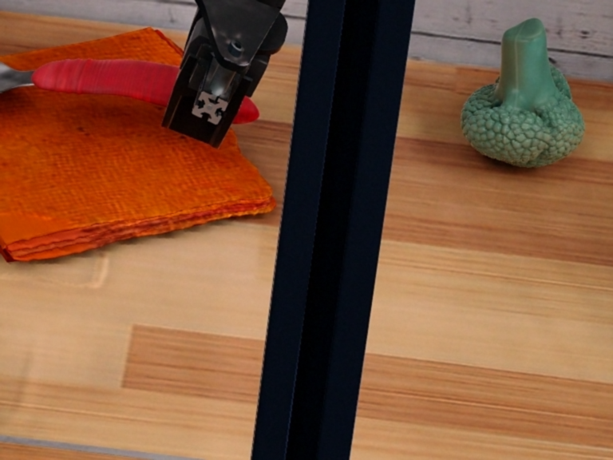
The picture puts the spoon at (120, 78) at a depth of 812mm.
Seen from the camera, the green toy at (518, 112) lies at a depth of 834mm.
The picture puts point (527, 32) at a depth of 835mm.
In camera coordinates, point (18, 196) has a depth of 809mm.
The straight-line distance between the spoon at (120, 78) and the green toy at (518, 112) is 149mm.
